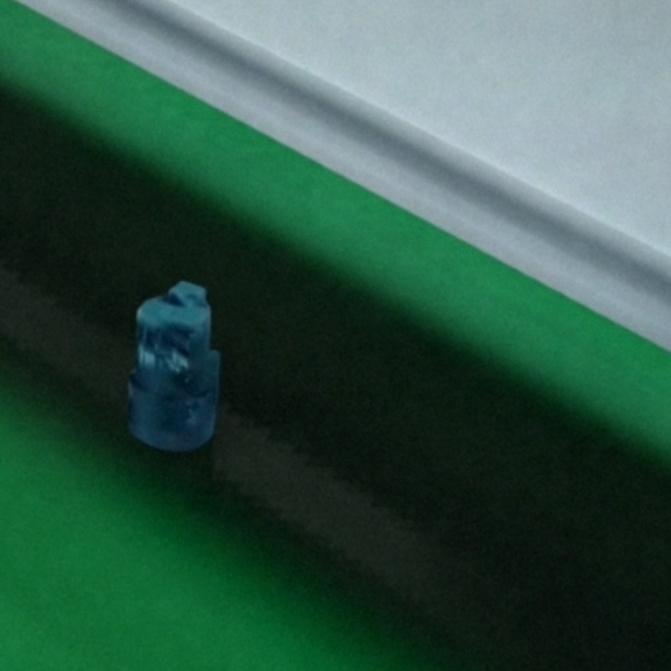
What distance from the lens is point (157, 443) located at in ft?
4.919

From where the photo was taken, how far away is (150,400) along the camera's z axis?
1489mm

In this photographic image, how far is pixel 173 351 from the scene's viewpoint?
4.833 ft

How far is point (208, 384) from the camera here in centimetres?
149.5

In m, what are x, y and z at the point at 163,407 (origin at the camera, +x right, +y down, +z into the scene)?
(-0.086, 0.036, 1.487)

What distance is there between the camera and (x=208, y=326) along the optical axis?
147.8cm

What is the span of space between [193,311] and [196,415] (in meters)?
0.053

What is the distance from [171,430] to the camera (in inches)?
58.76

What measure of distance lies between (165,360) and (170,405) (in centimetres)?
2.3

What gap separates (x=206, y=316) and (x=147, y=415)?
0.060 m

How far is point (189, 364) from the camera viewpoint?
4.849 ft

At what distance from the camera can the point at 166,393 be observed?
1487mm

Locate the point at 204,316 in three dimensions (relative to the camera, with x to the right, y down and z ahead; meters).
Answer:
(-0.065, -0.009, 1.477)

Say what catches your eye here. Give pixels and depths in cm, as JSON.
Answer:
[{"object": "blue housing", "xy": [186, 384], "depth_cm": 148.3}]
